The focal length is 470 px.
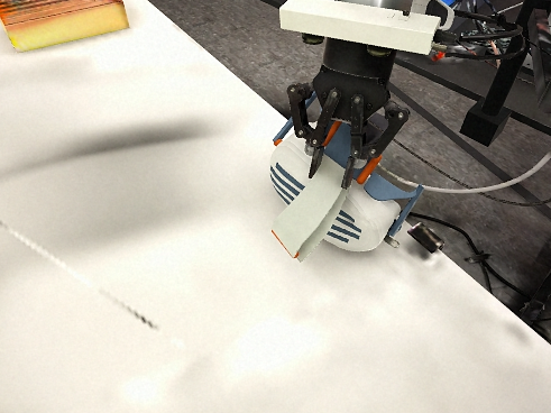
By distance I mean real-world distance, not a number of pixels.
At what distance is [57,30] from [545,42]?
0.84 m

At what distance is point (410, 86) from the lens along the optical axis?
2.13 m

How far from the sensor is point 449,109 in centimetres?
203.5

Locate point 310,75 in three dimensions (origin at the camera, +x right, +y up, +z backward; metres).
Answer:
(0.162, 0.608, -2.185)

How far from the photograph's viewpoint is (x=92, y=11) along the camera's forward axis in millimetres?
914

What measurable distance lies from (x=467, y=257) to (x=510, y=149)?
0.60 meters

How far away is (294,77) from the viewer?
217.3 centimetres

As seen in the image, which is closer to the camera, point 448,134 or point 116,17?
point 116,17

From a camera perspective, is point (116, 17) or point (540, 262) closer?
point (116, 17)

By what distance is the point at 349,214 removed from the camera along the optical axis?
562mm

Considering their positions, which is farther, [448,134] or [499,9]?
[448,134]

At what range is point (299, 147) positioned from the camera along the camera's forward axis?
0.59 meters

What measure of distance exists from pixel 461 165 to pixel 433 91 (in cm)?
46.7

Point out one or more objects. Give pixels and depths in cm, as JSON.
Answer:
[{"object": "rectangular block", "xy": [27, 33], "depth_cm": 88.9}]

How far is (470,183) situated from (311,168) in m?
1.40

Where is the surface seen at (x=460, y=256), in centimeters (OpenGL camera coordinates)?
(61.3, -16.5, -154.9)

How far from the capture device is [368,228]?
54.9cm

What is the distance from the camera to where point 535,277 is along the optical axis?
149.8 centimetres
